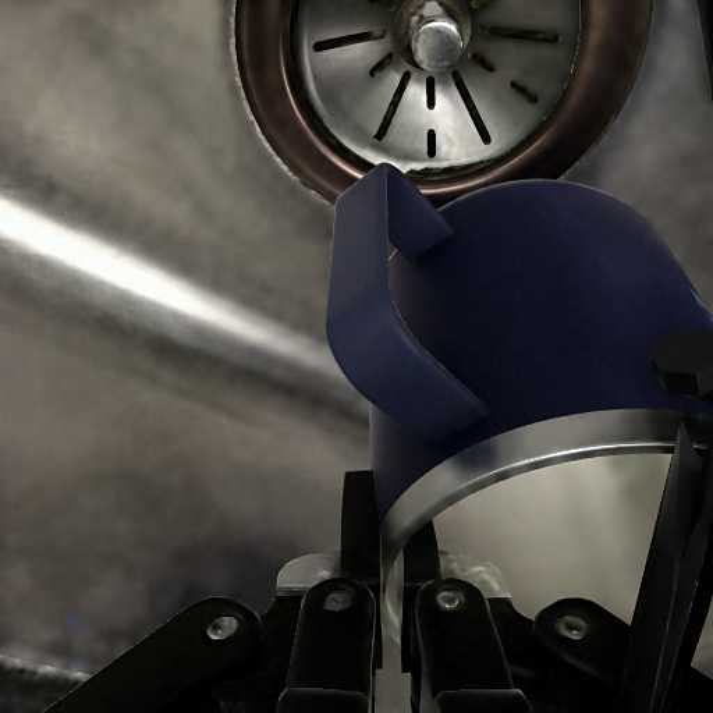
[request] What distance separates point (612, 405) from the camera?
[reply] Point (612, 405) sits about 11.4cm away.
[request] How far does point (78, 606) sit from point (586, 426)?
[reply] About 13.5cm, straight-line.
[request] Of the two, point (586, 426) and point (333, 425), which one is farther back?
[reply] I'd go with point (333, 425).
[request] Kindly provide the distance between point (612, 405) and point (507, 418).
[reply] It comes to 1.7cm.
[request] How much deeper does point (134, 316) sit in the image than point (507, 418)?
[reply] Roughly 11.5cm farther from the camera.
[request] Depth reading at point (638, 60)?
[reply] Point (638, 60) sits about 19.6cm away.
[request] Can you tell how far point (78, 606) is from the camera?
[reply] Roughly 17.3cm from the viewpoint.
